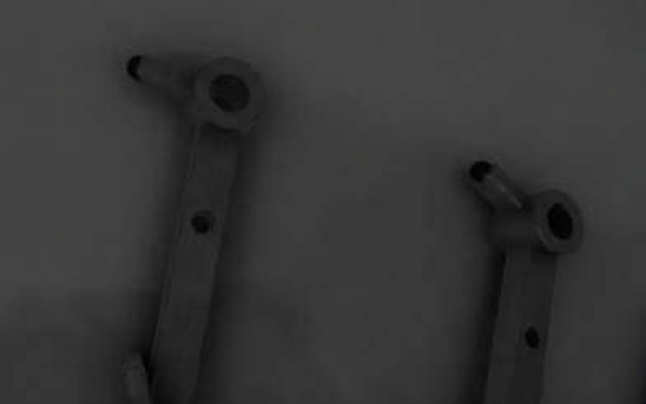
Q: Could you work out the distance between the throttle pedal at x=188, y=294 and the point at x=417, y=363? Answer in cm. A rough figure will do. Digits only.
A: 9
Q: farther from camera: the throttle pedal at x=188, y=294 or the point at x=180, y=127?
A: point at x=180, y=127
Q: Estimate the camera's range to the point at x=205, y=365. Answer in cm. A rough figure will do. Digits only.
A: 15
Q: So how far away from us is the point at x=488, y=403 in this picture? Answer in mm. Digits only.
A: 169
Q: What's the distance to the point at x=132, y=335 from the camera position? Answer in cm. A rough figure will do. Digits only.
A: 14
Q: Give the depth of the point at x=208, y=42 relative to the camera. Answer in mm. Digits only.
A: 167
